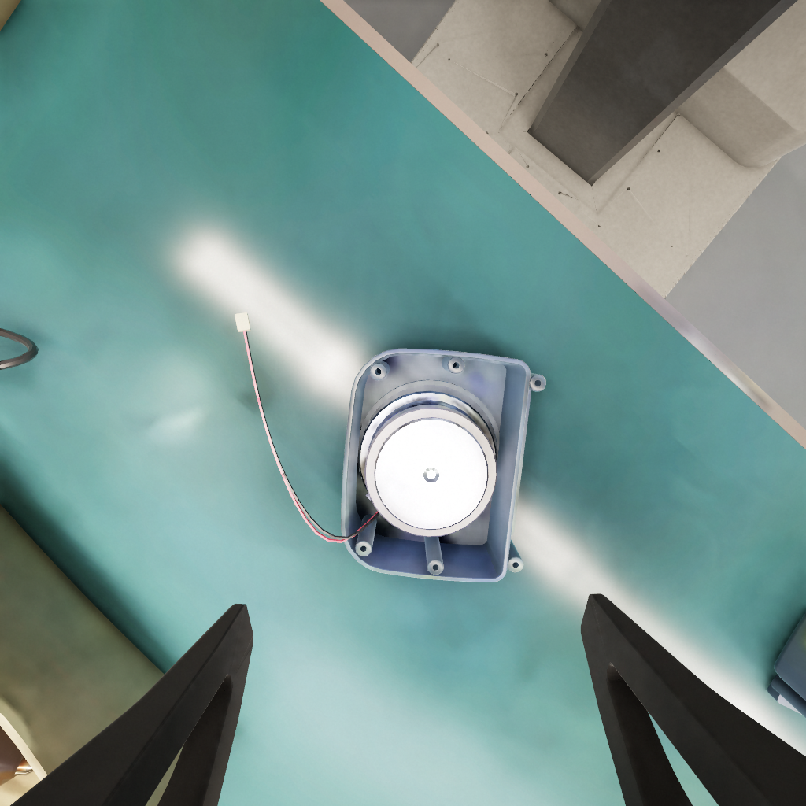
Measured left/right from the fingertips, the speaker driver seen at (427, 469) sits 0.005 metres right.
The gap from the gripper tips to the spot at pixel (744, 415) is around 0.164 metres.
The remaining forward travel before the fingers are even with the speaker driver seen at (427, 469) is 0.049 metres.
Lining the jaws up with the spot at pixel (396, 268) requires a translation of 0.006 metres left and 0.063 metres up.
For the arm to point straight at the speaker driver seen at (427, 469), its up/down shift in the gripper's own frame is 0.010 metres up.
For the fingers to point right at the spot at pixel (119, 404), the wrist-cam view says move up.
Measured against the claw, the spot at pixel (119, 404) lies left.
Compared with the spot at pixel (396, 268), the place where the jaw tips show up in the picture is lower.
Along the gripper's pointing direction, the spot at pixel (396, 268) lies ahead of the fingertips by 0.111 metres.
